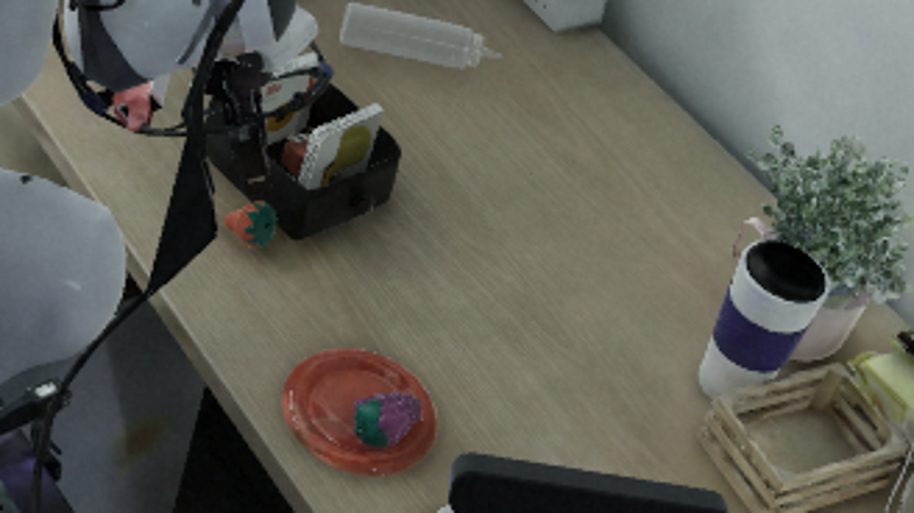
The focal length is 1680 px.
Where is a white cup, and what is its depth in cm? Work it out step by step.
Position in the image: (756, 338)
Edges: (719, 312), (796, 342)
Size in pixels = sqrt((796 - 719)^2 + (342 - 312)^2) = 83 px
True size ≈ 7.8 cm
Distance = focal length * true size / size in pixels = 1680 * 7.8 / 83 = 157.9 cm
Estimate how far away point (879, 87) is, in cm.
186.6
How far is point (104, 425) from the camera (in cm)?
196.3
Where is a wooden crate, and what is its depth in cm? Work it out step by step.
Position in the image: (792, 458)
Edges: (719, 466), (883, 414)
Size in pixels = sqrt((883 - 719)^2 + (466 - 414)^2) = 172 px
True size ≈ 17.4 cm
Distance = focal length * true size / size in pixels = 1680 * 17.4 / 172 = 170.0 cm
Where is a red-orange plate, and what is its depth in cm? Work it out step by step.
Position in the image: (316, 422)
Edges: (284, 412), (436, 412)
Size in pixels = 436 - 284 = 152 px
True size ≈ 14.0 cm
Distance = focal length * true size / size in pixels = 1680 * 14.0 / 152 = 154.7 cm
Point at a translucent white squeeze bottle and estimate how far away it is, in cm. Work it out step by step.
Position in the image: (405, 26)
Edges: (342, 22), (473, 50)
Size in pixels = sqrt((473 - 342)^2 + (50 - 22)^2) = 134 px
True size ≈ 15.6 cm
Distance = focal length * true size / size in pixels = 1680 * 15.6 / 134 = 195.6 cm
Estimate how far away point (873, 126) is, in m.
1.881
